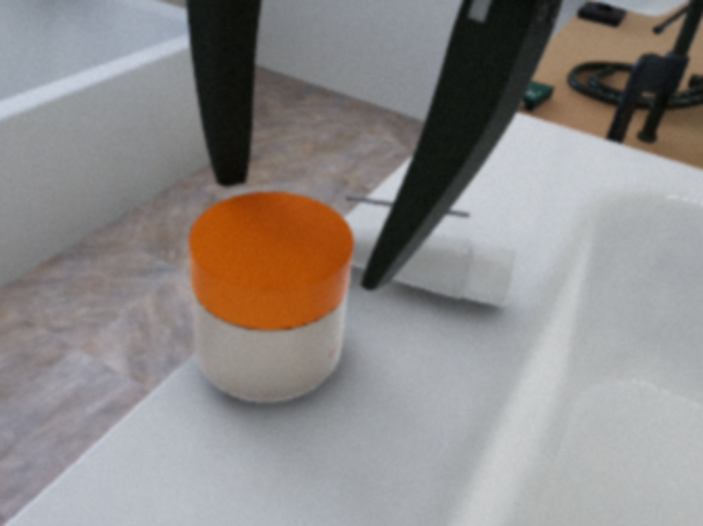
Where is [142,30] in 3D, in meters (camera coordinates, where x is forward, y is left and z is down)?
(1.951, 0.633, -0.710)

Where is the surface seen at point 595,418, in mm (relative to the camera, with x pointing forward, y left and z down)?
(424, -156, 98)

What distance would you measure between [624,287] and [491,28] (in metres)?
0.31

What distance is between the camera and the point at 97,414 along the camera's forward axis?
49.87 inches

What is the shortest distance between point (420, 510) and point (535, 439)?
0.17 meters

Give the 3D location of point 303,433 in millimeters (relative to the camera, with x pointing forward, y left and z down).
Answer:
(242, 17, 60)

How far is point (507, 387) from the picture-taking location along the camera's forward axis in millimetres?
272

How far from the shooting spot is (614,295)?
1.414 feet

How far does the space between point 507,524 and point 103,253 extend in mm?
1456

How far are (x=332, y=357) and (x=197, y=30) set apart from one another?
0.13 m

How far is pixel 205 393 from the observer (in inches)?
10.00

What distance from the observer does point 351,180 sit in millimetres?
1985

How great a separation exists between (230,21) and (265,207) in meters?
0.07

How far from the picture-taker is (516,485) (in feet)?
1.15

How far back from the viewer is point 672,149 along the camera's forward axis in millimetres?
592

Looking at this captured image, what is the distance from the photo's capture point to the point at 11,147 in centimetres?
136.7

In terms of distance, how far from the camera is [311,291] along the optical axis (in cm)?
21.9
